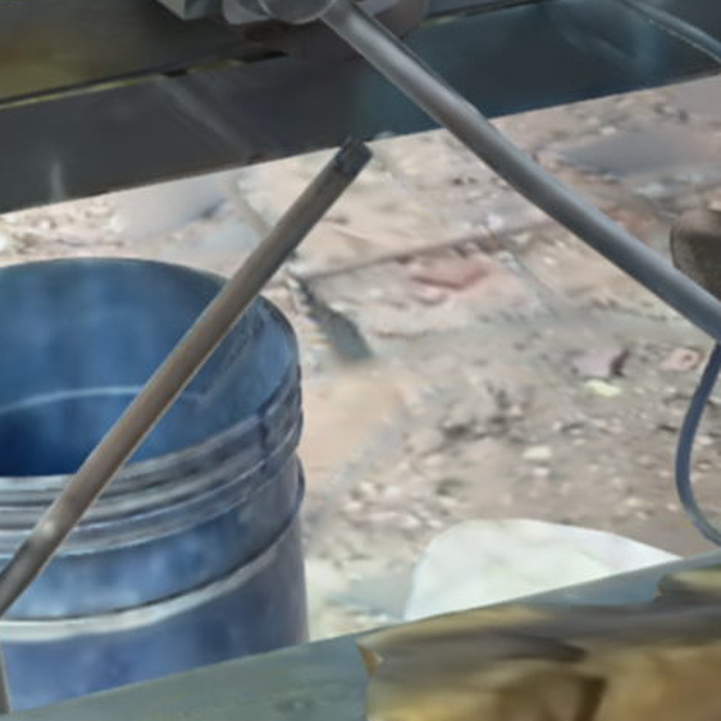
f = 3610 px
- How far is pixel (521, 542) to pixel (69, 79), in meters?
- Roughly 0.68 meters in a straight line.
- Could you estimate how far pixel (470, 139) is from the camera, in meters?
- The depth is 1.47 meters.
- Estimate the camera's range to pixel (69, 79). Use meters.
- 1.54 meters, roughly.
- For this image, determine the depth of pixel (608, 569). Use meters.
- Its depth is about 2.09 meters.
